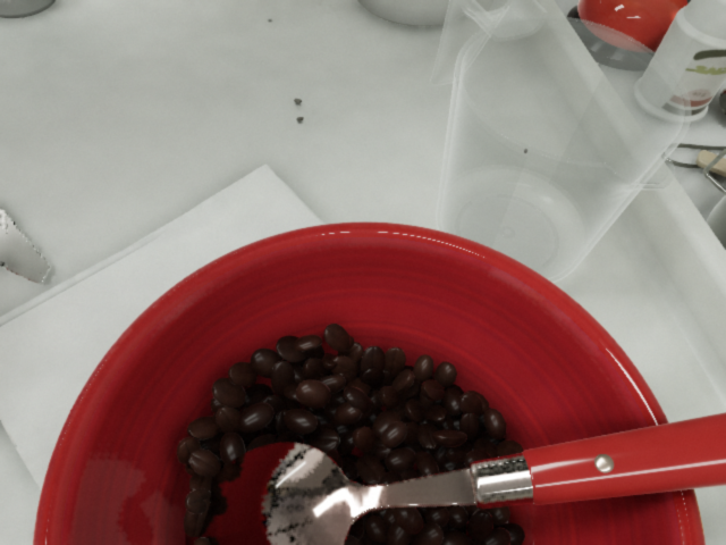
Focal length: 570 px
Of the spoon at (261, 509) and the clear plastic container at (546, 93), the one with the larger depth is the clear plastic container.
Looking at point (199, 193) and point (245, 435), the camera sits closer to point (245, 435).
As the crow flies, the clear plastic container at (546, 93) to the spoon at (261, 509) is 7.8 inches.
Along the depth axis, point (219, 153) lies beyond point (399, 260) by 3.8 inches.
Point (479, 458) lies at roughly 7.4 inches from the camera.
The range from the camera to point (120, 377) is 6.2 inches.
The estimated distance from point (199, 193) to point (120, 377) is 5.3 inches.
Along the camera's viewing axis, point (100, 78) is 12.4 inches out.
